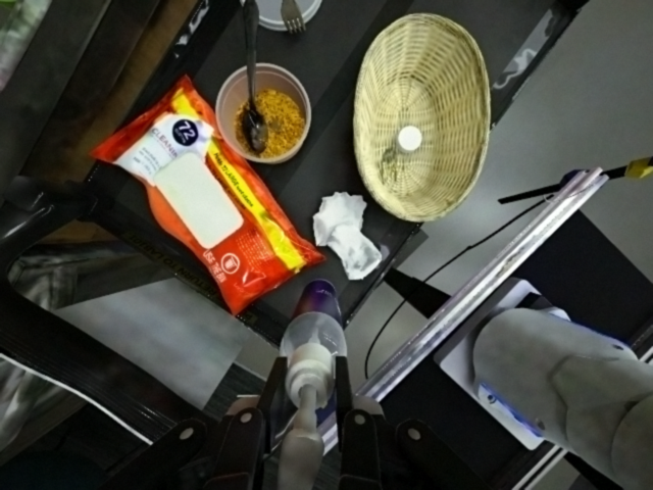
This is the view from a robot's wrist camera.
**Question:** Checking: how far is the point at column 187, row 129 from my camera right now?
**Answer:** 23.9 cm

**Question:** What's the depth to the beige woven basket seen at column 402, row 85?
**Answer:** 27.8 cm

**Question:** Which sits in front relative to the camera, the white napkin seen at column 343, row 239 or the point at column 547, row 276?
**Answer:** the white napkin seen at column 343, row 239

